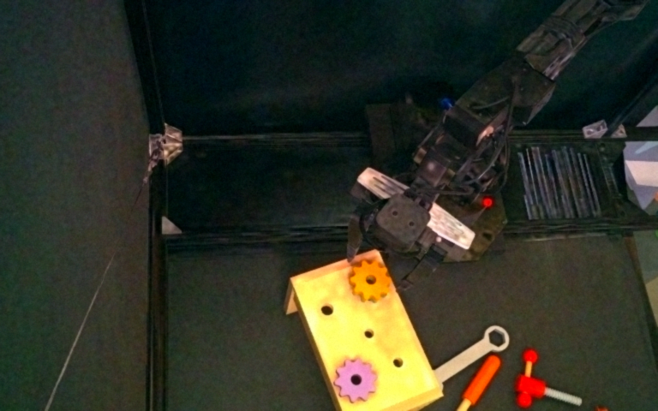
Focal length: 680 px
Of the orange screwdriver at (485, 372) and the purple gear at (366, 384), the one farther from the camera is the orange screwdriver.
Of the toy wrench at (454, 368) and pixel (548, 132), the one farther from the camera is pixel (548, 132).
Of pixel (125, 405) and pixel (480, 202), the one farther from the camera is pixel (480, 202).
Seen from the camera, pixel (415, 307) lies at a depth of 102 cm.
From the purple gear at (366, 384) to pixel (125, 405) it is 28 cm.
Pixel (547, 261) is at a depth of 108 cm.
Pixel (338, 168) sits 111 cm from the camera.
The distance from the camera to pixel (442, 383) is 98 cm.
